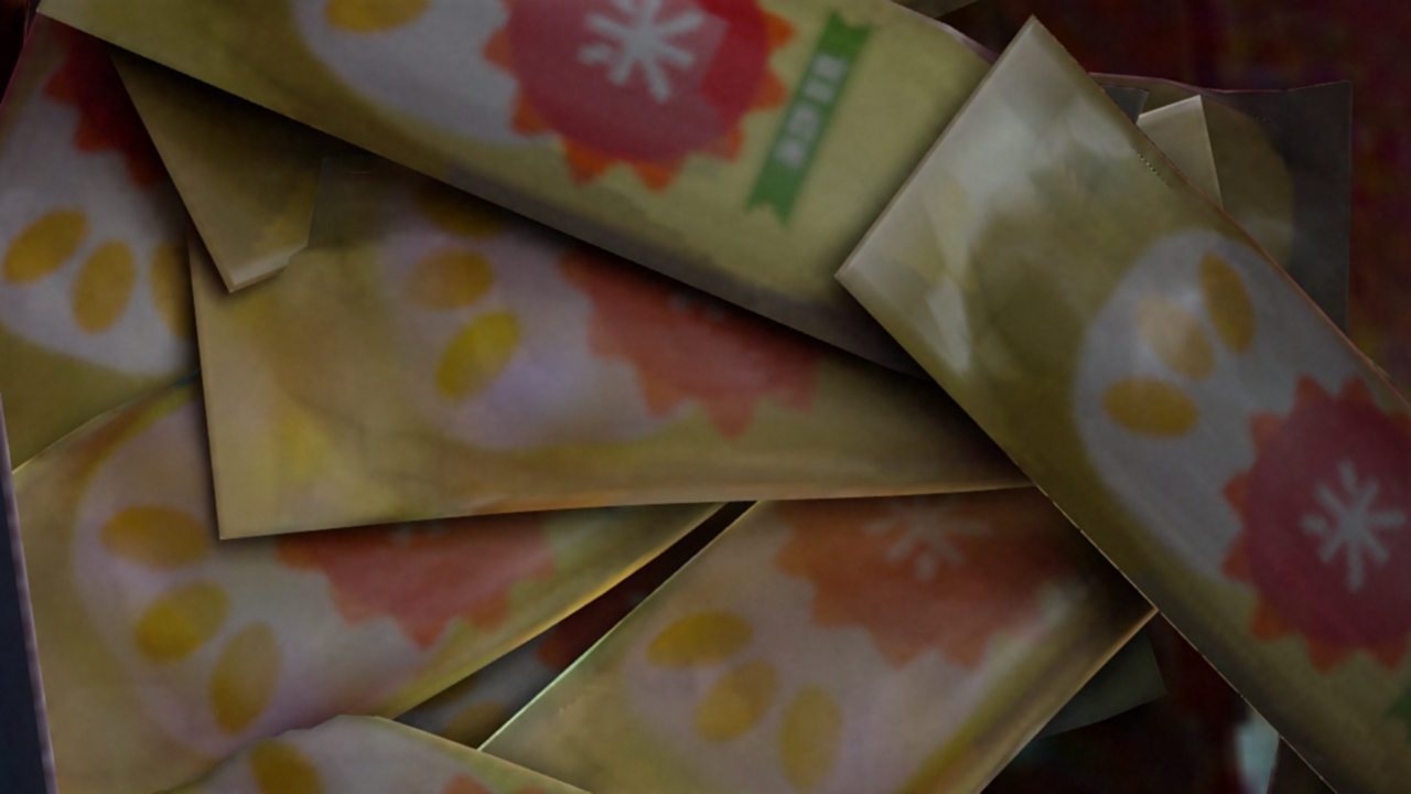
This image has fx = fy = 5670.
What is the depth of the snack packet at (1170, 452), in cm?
60.7
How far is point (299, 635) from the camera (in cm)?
58.6
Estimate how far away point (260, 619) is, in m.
0.586
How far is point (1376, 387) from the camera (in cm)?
59.0
